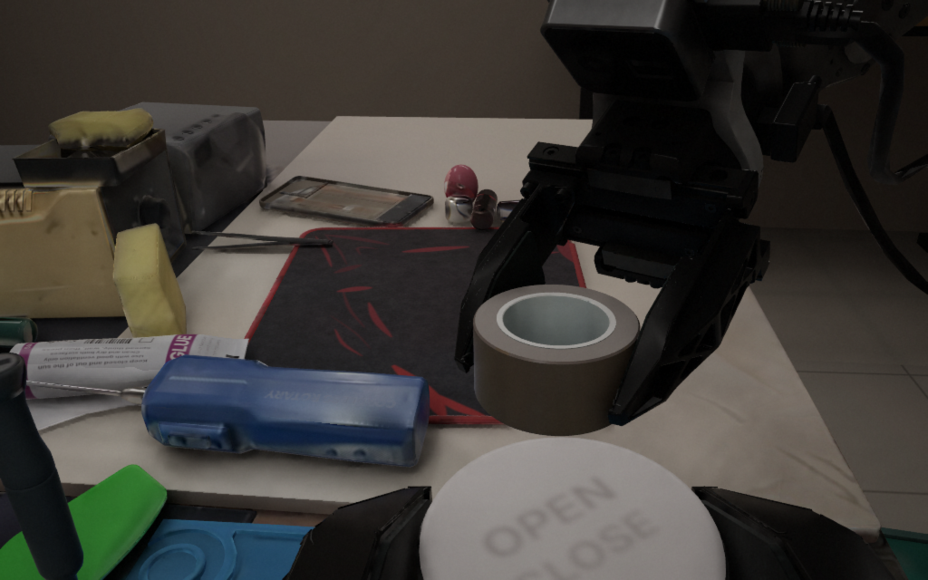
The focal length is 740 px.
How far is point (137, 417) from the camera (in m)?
0.375
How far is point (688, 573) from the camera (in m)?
0.077
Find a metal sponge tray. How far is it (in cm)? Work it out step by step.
Position in the image: (61, 165)
Endpoints: (16, 168), (159, 154)
Apparent size = √((159 − 16)² + (168 − 154)²) = 144 px
Physical size ≈ 8.6 cm
Distance from the camera = focal length × physical size / apparent size = 740 × 8.6 / 144 = 44.2 cm
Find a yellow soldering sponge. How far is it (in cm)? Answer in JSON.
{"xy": [111, 138], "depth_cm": 45.0}
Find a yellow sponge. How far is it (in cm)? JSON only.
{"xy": [138, 272], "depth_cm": 40.9}
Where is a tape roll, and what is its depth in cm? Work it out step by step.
Position in the image: (582, 362)
Endpoints: (474, 360), (628, 360)
Apparent size = 628 − 474 = 154 px
Physical size ≈ 4.4 cm
Distance from the camera = focal length × physical size / apparent size = 740 × 4.4 / 154 = 21.1 cm
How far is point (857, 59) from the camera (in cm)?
30.3
